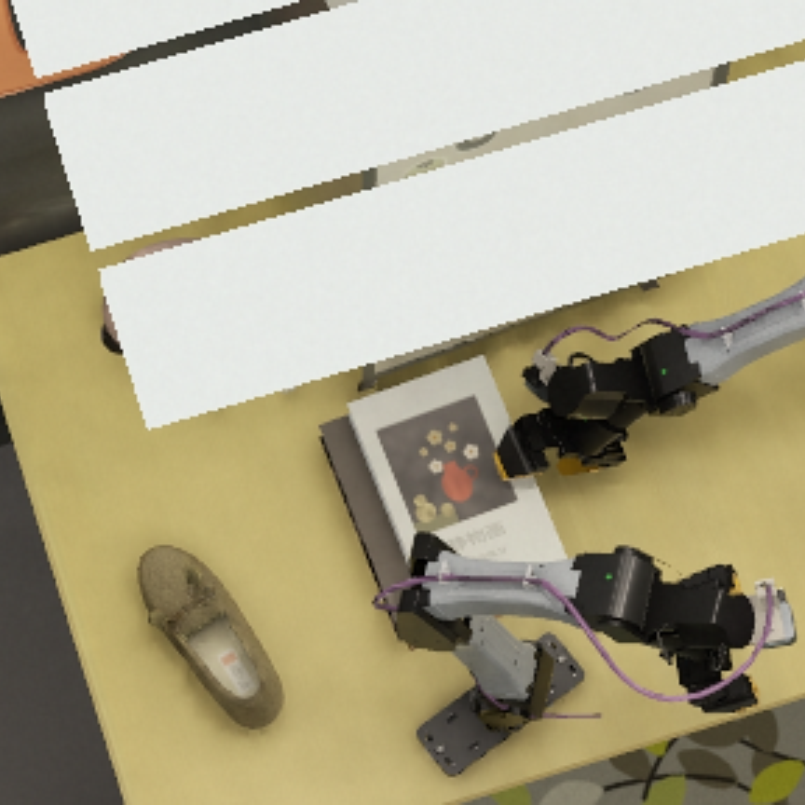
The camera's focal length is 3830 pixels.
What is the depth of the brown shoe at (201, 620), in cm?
450.8
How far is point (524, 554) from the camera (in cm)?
433.1
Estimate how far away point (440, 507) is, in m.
4.354
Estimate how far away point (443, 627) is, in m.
4.014
